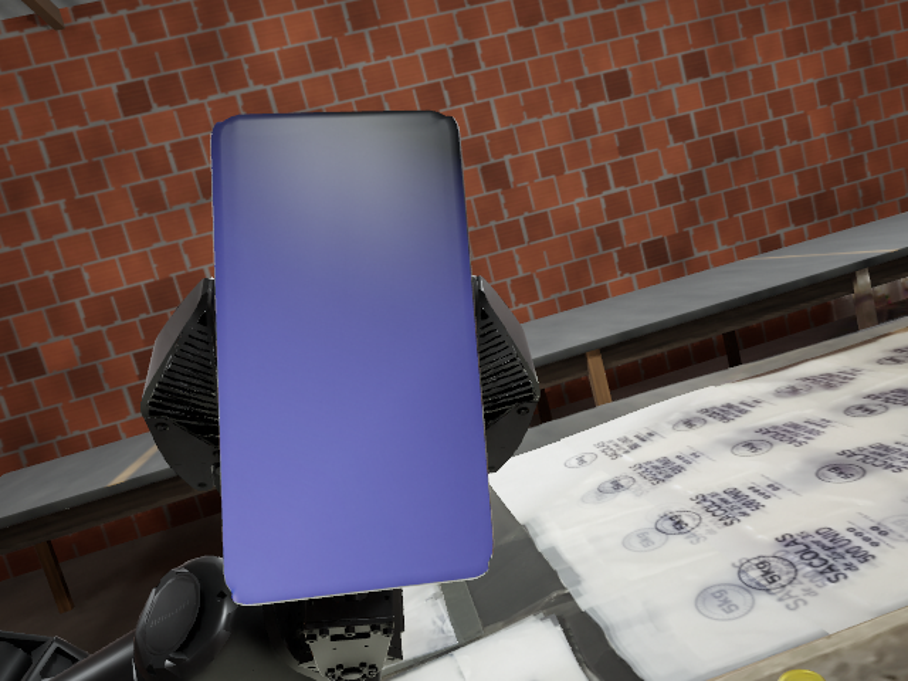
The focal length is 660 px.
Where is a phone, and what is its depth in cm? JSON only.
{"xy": [309, 416], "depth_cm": 19.1}
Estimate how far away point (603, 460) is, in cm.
135.0
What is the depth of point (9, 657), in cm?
50.4
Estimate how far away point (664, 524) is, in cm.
101.6
